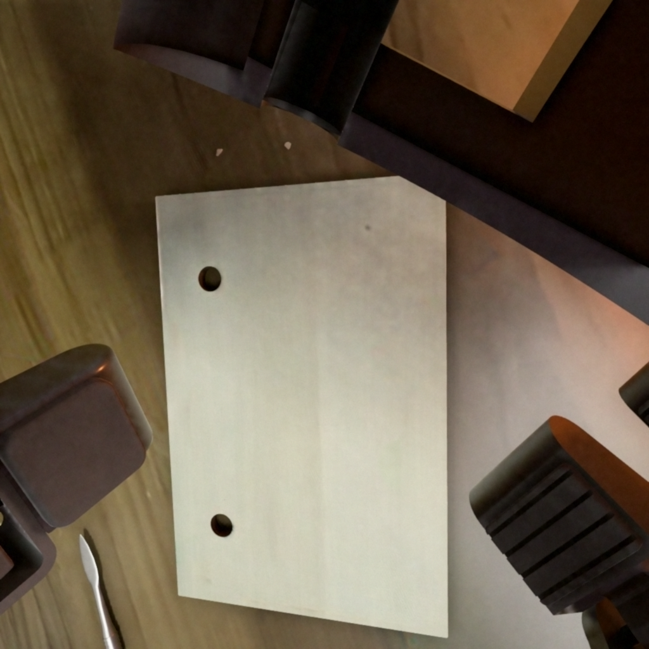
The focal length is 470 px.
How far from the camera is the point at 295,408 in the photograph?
0.17 meters

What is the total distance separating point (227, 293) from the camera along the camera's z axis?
169 millimetres

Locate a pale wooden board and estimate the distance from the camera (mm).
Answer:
(354, 479), 163 mm

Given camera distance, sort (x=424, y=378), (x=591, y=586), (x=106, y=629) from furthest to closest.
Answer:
(x=106, y=629) → (x=424, y=378) → (x=591, y=586)

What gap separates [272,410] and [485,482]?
93mm

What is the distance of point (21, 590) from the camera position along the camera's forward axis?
7.3 cm

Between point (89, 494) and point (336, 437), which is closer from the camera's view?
point (89, 494)

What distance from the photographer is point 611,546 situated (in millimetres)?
71

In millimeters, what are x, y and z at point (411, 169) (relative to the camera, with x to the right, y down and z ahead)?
(3, -6, 19)

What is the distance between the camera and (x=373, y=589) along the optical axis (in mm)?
165

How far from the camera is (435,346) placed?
0.500 ft

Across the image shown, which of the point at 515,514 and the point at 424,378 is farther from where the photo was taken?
the point at 424,378

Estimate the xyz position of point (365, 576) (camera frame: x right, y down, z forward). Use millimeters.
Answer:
(14, 89, 166)

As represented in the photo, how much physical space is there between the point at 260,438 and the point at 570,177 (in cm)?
16.0

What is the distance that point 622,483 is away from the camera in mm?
78

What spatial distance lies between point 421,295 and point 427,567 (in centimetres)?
9.2

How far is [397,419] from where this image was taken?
158 millimetres

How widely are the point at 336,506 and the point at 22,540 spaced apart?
0.11 m
